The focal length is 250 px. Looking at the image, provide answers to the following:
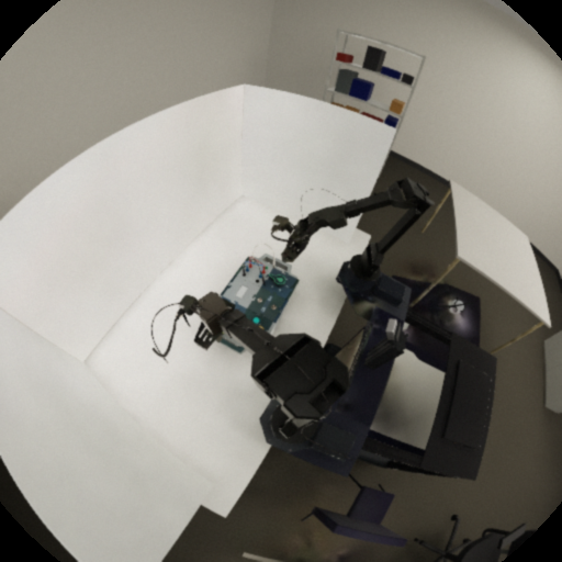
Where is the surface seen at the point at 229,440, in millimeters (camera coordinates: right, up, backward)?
(-161, -504, -654)

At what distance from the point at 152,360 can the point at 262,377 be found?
63.2cm

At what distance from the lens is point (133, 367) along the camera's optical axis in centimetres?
73.2

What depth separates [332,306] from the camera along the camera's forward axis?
0.964 metres

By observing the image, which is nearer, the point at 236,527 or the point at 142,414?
the point at 142,414

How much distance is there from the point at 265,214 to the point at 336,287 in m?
0.515

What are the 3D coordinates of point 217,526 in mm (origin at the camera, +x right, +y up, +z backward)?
(-372, -1447, -900)

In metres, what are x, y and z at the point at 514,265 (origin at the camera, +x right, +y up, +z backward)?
(1.882, 0.128, -1.351)

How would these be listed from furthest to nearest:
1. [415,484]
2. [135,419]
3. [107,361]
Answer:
[415,484] → [107,361] → [135,419]

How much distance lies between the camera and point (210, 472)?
584mm

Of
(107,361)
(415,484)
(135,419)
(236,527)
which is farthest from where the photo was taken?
(415,484)

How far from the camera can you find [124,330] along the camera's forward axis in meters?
0.798

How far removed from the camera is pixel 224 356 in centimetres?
80.8

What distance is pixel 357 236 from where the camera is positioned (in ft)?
3.953

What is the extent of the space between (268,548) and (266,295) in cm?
154.7

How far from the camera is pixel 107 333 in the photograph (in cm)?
77.7

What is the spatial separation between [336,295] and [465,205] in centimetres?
169.9

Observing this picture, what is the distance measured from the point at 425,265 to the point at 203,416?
2.359 m

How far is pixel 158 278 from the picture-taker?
3.089 feet

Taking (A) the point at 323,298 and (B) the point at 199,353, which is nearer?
(B) the point at 199,353

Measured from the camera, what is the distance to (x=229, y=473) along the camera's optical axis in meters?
0.592

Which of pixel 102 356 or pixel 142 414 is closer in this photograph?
pixel 142 414

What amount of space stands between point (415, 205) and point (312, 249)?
0.596 m
